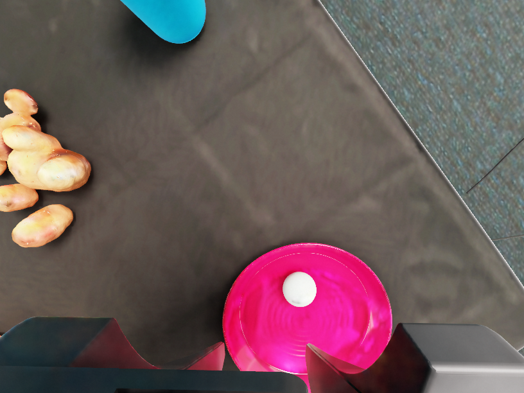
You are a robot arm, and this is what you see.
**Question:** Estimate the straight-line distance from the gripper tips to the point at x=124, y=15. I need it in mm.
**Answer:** 338mm.

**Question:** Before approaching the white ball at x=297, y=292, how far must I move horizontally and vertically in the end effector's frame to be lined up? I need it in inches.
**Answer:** 1.2in to the right, 0.9in down.

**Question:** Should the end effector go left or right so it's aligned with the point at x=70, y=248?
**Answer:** Left.

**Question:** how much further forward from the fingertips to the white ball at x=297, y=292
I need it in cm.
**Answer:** 8.1cm.

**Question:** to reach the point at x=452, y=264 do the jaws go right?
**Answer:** Yes.

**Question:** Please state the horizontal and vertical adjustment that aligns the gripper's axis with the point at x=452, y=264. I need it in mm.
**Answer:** 212mm to the right, 15mm down.

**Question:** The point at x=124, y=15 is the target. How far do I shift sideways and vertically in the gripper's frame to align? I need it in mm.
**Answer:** 150mm to the left, 241mm up.

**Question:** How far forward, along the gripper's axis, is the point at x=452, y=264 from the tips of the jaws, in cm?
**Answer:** 12.2cm.

